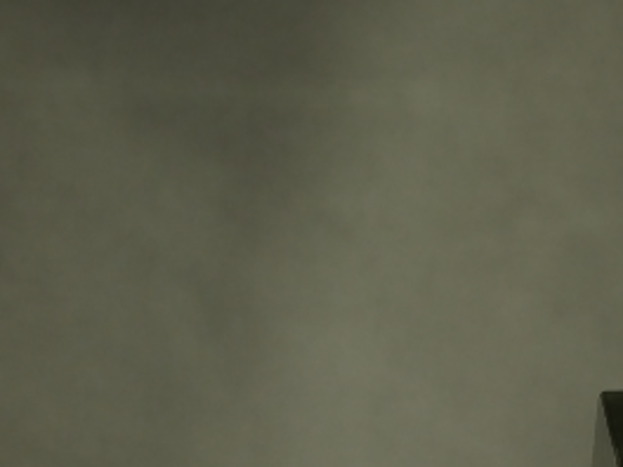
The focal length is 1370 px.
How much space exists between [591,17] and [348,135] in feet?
0.16

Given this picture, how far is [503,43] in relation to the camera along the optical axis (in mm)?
246

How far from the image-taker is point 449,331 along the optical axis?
0.858 feet

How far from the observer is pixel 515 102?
0.25 m

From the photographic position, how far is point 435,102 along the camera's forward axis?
0.821 ft

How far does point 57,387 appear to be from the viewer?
0.893ft

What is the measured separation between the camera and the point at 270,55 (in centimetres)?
25.1

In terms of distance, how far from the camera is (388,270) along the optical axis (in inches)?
10.21

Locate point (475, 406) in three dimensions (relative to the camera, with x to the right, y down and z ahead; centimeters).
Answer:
(3.2, 3.4, 26.5)

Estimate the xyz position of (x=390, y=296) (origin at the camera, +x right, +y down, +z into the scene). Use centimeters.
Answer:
(1.5, 1.2, 26.1)

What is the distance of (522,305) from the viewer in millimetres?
259

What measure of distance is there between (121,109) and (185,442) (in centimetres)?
6.7

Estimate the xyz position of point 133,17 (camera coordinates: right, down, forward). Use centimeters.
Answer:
(-3.2, -3.9, 25.1)

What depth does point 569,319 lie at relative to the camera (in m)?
0.26
